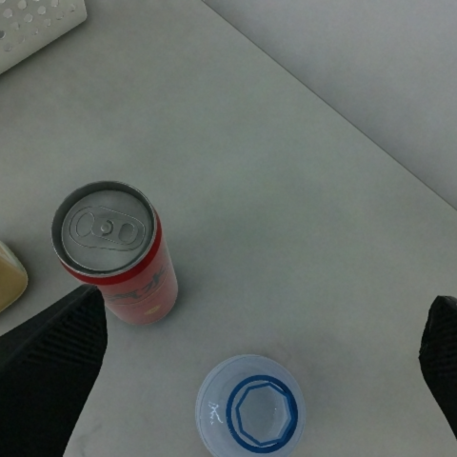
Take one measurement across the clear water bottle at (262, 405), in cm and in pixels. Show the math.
Physical size ≈ 6.2 cm
Edge pixels: (195, 405), (305, 405)
Size in pixels = 305 - 195 = 110 px
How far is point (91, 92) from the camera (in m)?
0.43
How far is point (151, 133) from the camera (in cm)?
41.9
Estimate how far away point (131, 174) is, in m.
0.40
